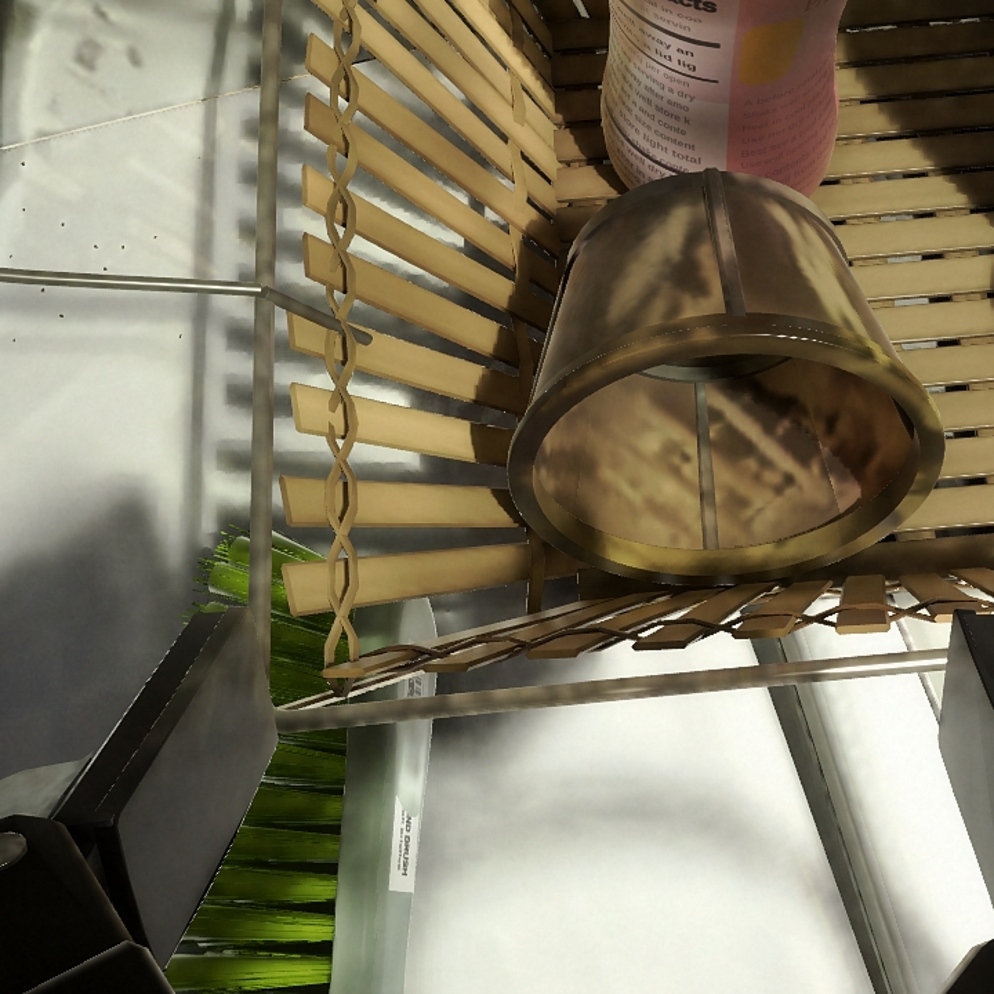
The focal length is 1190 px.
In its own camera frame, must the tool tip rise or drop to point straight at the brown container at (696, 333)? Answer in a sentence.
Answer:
It has to go up to point at the brown container at (696, 333).
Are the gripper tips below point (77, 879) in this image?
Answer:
No.
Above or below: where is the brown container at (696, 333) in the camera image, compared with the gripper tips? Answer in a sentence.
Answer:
The brown container at (696, 333) appears above the gripper tips in the camera image.
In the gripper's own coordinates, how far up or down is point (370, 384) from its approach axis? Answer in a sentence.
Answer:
The up/down move of the end effector in its own frame that lines it up with point (370, 384) is 39 millimetres down.
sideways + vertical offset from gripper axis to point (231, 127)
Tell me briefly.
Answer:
Roughly 129 millimetres left and 21 millimetres up.
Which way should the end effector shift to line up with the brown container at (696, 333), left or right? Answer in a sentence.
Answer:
It's right for the brown container at (696, 333).
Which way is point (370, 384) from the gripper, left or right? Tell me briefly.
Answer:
Left, no doubt.
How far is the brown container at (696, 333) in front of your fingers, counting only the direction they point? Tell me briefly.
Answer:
The brown container at (696, 333): 72 millimetres.
